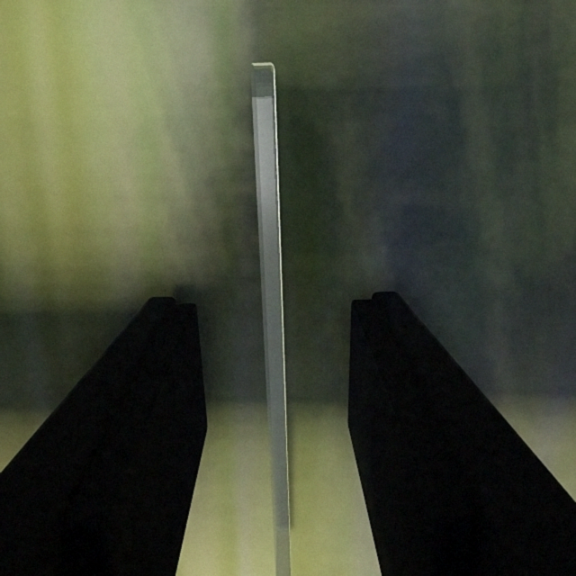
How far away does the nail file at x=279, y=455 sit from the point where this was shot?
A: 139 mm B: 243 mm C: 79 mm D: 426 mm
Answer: C
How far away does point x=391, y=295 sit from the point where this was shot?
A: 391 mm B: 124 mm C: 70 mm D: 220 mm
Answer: C
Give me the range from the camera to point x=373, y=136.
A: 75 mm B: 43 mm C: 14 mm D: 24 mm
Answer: A
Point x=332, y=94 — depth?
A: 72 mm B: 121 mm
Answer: A
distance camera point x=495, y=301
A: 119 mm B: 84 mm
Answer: B
